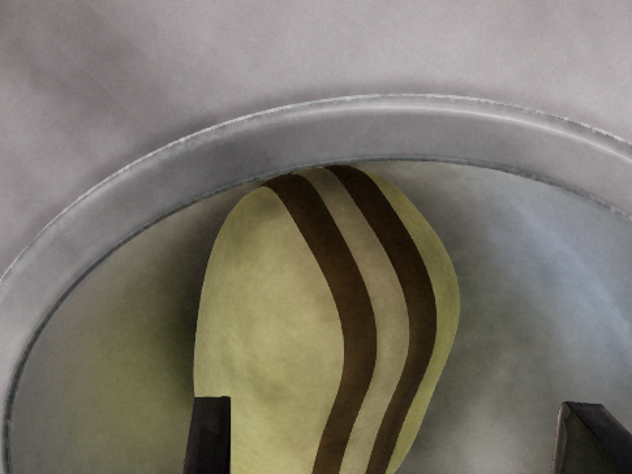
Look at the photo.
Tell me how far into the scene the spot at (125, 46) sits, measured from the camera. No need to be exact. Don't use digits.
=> Twelve centimetres.
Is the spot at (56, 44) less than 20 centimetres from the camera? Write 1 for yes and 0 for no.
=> 1
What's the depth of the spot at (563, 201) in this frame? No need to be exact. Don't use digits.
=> Nineteen centimetres.
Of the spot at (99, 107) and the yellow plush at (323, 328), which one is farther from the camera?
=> The yellow plush at (323, 328).
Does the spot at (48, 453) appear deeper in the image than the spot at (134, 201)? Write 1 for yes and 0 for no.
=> 1
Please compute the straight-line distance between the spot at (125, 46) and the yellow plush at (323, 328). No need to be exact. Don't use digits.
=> Six centimetres.
